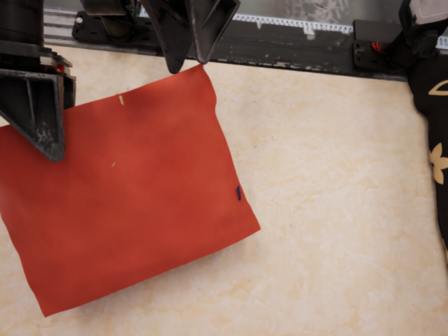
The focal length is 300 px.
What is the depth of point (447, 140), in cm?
57.5
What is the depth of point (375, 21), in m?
0.72
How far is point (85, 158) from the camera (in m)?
0.33
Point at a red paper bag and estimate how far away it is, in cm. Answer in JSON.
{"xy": [117, 209], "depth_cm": 36.3}
